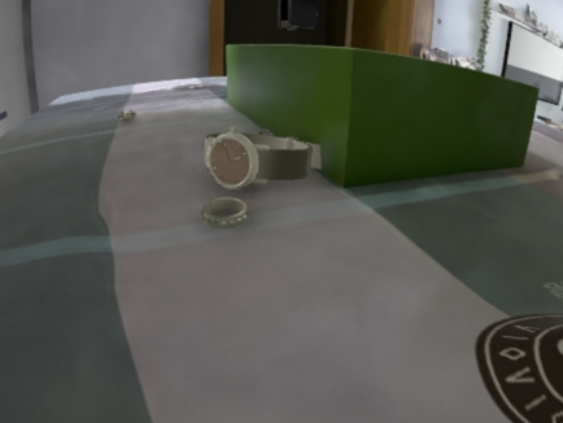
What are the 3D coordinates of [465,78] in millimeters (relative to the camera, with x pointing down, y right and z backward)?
(-87, 118, -185)

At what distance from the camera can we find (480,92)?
195 mm

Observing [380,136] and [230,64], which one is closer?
[380,136]

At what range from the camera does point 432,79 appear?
0.18m

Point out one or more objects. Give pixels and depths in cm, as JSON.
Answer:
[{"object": "beige watch", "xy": [248, 155], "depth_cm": 16.7}, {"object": "green open box", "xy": [348, 117], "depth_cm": 16.8}, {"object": "studded band ring", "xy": [218, 205], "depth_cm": 15.8}]

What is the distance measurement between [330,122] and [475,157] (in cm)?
12.1

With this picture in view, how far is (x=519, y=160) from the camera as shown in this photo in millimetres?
249

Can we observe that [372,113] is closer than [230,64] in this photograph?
Yes

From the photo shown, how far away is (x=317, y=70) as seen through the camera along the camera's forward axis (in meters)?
0.19

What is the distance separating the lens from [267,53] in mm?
254

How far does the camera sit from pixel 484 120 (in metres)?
0.21

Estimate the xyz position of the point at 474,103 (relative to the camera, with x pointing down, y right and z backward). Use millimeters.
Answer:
(-75, 131, -197)

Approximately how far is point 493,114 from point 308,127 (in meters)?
0.14

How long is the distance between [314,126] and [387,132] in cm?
4.7

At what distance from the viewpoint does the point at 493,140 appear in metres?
0.22

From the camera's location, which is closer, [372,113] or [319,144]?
[372,113]

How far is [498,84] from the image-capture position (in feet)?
0.65
